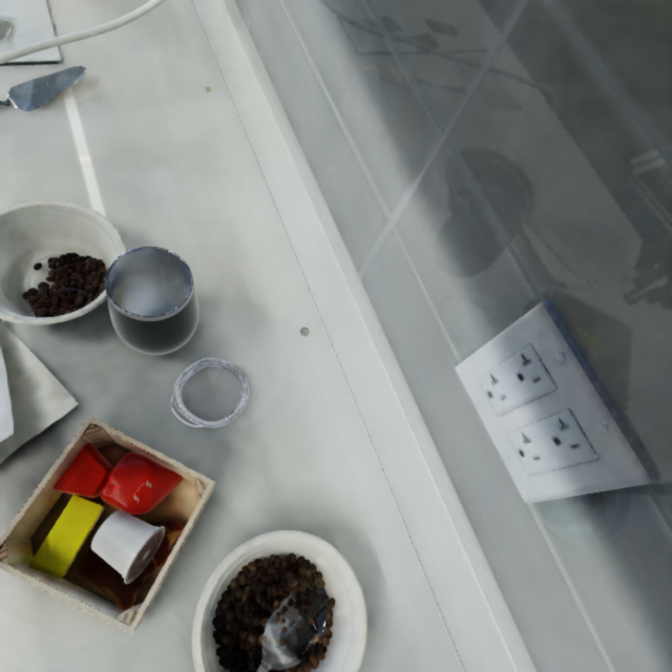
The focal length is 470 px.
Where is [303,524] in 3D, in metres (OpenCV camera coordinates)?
(-0.034, 0.202, 0.498)

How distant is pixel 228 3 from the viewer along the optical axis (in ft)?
2.134

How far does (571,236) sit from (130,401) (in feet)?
1.471

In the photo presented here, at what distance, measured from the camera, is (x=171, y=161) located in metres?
0.646

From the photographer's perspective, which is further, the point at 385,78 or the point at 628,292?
the point at 385,78

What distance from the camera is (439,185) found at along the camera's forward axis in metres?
0.354

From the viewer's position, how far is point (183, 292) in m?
0.525

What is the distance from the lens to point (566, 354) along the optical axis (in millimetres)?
276

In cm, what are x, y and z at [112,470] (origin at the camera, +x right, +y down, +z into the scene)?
(-20.5, 12.4, 42.8)

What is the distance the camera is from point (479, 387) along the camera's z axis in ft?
1.177

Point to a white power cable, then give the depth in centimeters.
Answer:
[102, 30], 56.6 centimeters

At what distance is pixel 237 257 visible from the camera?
611 mm

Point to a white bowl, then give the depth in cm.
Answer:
[351,650], 42.3 cm

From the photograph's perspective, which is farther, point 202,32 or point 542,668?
point 202,32

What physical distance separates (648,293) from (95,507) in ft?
1.509

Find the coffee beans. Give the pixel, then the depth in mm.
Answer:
(91, 270), 540 mm

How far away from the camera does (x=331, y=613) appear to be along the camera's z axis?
0.452 meters

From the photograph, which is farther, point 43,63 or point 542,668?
point 43,63

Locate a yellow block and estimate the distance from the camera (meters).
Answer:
(85, 517), 0.422 meters

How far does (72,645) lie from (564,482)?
43.3 centimetres

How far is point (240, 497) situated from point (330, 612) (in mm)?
143

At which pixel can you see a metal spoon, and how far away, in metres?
[271, 651], 0.421 metres
